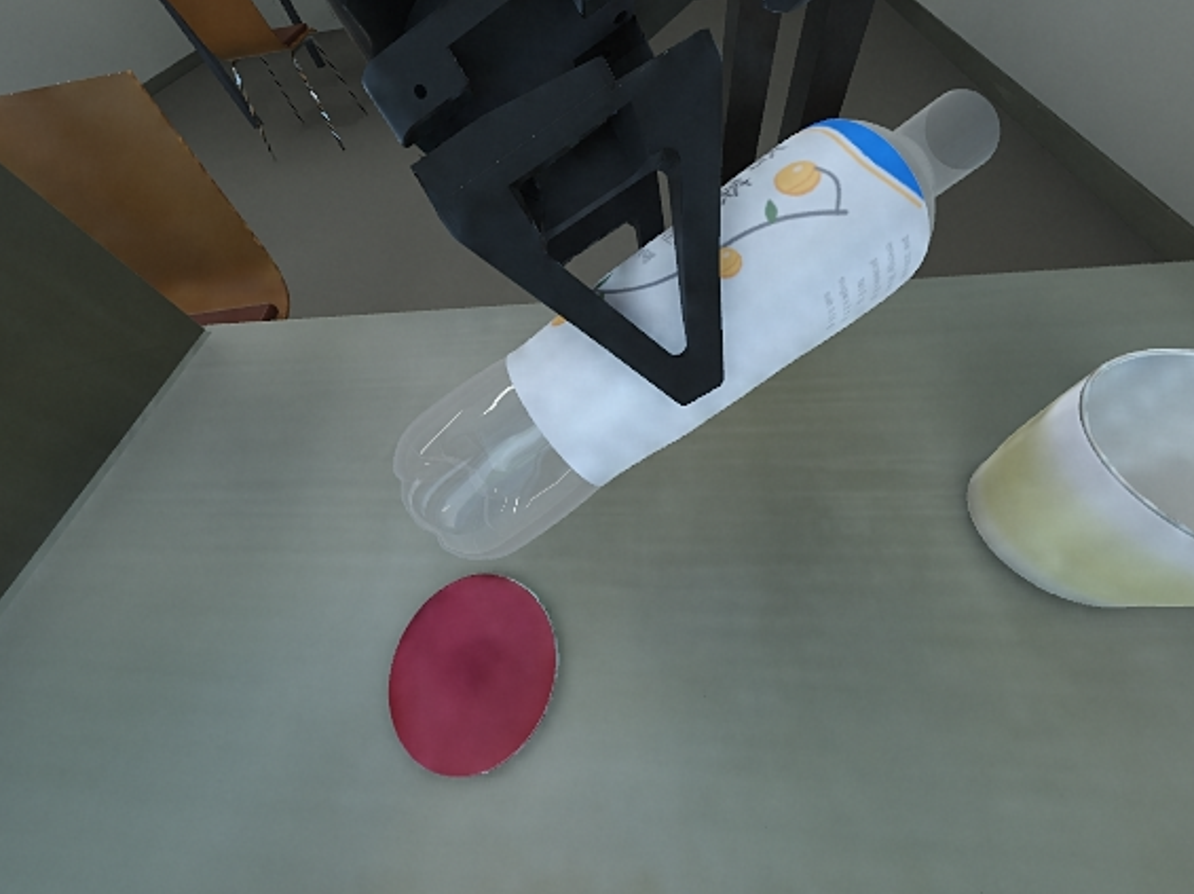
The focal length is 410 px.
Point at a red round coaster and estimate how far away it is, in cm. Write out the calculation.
Location: (468, 662)
Opposite edges: (399, 638), (546, 712)
Size in the image = √((546 − 399)² + (712 − 638)²) = 165 px
Physical size ≈ 8.9 cm
Distance from the camera = focal length × physical size / size in the image = 410 × 8.9 / 165 = 22.1 cm
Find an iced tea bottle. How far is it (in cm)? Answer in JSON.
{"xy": [808, 214], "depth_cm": 11.0}
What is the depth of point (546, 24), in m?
0.091
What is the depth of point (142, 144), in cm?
72.0
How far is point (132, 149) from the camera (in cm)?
72.4
